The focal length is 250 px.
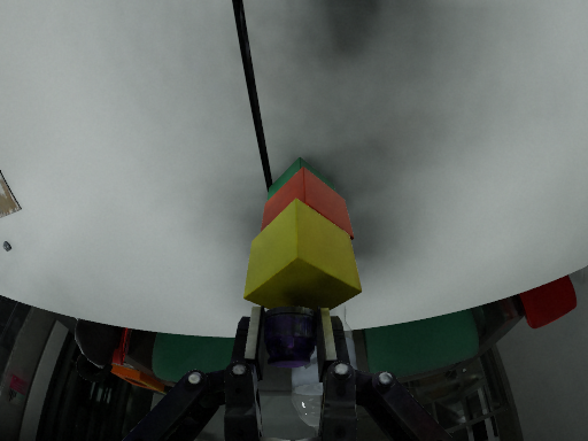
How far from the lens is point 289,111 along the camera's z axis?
0.216 m

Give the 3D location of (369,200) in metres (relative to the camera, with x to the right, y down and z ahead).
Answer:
(0.086, -0.023, 0.280)

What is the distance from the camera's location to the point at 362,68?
0.616 ft

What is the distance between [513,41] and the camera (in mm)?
144

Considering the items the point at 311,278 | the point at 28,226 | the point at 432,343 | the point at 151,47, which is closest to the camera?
the point at 311,278

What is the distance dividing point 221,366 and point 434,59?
3.438ft

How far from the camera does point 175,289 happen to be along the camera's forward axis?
15.80 inches

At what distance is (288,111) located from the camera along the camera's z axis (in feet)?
0.708

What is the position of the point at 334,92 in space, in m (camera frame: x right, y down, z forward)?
(0.036, -0.113, 0.203)

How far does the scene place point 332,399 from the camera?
0.263ft

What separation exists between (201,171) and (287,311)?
0.188 metres

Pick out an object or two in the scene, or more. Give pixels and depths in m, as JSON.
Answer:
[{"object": "yellow block", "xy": [295, 249], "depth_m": 0.122}, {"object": "red block", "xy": [310, 185], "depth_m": 0.182}]

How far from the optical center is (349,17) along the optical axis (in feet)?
0.520

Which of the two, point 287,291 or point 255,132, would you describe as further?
point 255,132

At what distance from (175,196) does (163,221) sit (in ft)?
0.154

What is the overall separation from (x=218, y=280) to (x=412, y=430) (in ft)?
1.164

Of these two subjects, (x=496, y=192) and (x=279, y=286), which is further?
(x=496, y=192)

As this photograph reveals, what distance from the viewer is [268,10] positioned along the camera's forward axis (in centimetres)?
15.6
